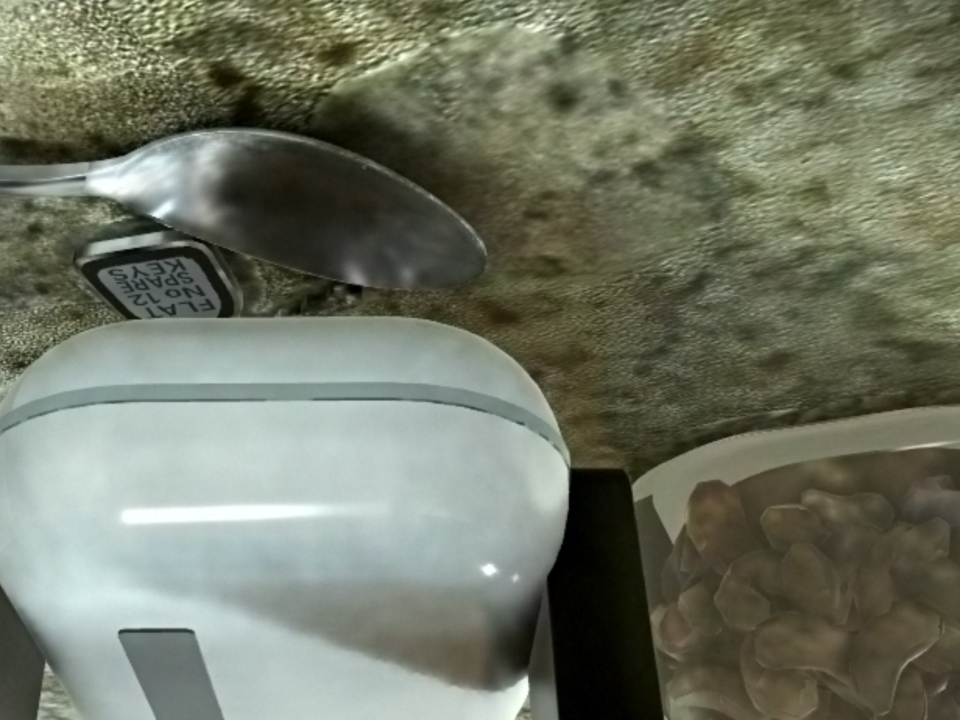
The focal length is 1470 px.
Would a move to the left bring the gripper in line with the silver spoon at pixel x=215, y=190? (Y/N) Y
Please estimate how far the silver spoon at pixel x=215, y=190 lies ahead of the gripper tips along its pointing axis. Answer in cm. about 10.1 cm
